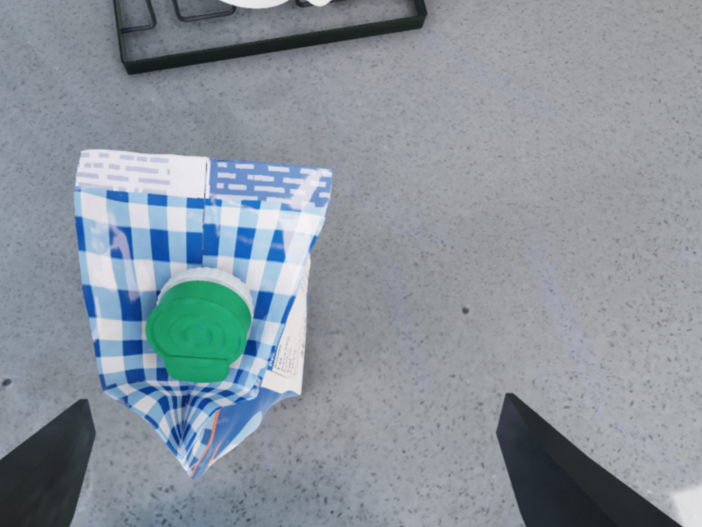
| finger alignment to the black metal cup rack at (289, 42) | left 3 mm and up 55 mm |
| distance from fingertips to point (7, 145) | 345 mm |
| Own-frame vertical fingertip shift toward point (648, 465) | down |
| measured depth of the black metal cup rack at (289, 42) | 369 mm |
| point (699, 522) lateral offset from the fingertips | right 249 mm |
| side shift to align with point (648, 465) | right 222 mm |
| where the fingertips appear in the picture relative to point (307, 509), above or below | above |
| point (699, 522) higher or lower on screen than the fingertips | lower |
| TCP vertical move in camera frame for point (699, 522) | down |
